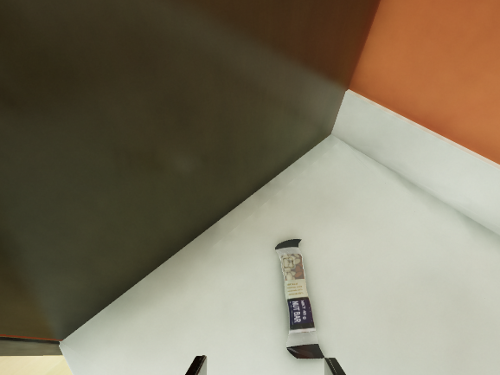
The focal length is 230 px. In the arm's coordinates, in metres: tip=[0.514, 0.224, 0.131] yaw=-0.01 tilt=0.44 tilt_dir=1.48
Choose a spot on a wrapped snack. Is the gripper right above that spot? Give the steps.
Wrapped snack: pixel (300, 334)
Where the gripper would land: (259, 362)
Offset right in the image ≈ 0.053 m
Offset up in the image ≈ 0.030 m
Image right, in the arm's axes = (cos(yaw), sin(yaw)) = (cos(-0.01), sin(-0.01)) = (1.000, -0.010)
Image up, in the arm's axes = (-sin(yaw), cos(yaw)) = (0.010, 1.000)
Move = offset right × image right + offset up × image up = 0.053 × (1.000, -0.010) + 0.030 × (0.010, 1.000) = (0.053, 0.029) m
New position = tip + move = (0.514, 0.224) + (0.053, 0.029) = (0.567, 0.253) m
Distance to move = √(0.053² + 0.029²) = 0.060 m
Lined up (within 0.02 m)? 0.060 ≥ 0.02, so no
